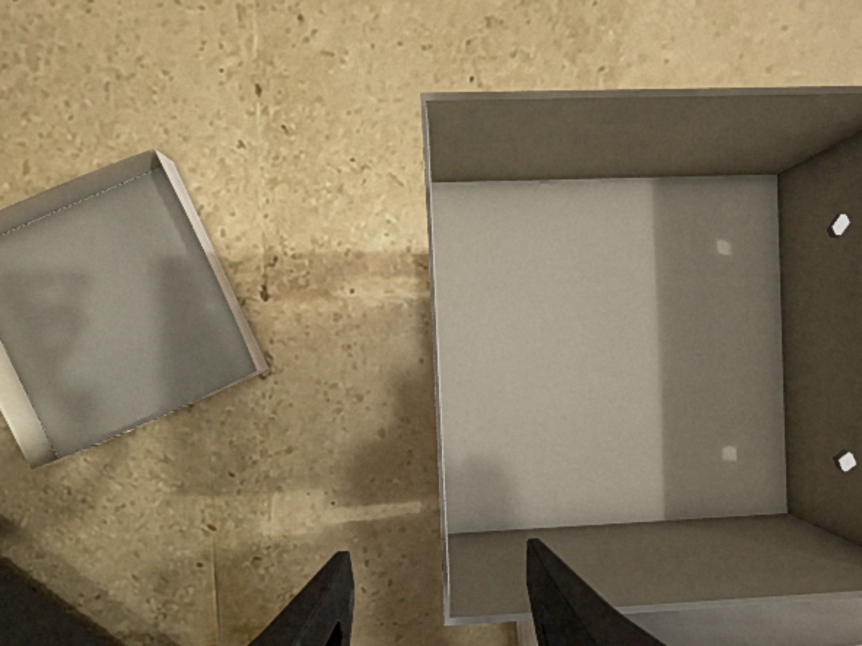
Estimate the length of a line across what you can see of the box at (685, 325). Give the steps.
True size ≈ 20.0 cm
Endpoints: (680, 89), (693, 609)
Size in pixels = √((693 − 680)² + (609 − 89)²) = 520 px
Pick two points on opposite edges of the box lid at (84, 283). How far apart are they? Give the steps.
True size ≈ 20.7 cm
Endpoints: (42, 192), (148, 422)
Size in pixels = √((148 − 42)² + (422 − 192)²) = 253 px
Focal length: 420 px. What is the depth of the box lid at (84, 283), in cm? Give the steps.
Depth = focal length × true size ÷ size in pixels = 420 × 20.7 ÷ 253 = 34.4 cm
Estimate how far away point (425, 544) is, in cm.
38.0
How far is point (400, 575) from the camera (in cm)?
38.0
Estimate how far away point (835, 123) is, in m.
0.17
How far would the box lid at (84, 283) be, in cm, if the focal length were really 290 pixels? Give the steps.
Depth = focal length × true size ÷ size in pixels = 290 × 20.7 ÷ 253 = 23.7 cm
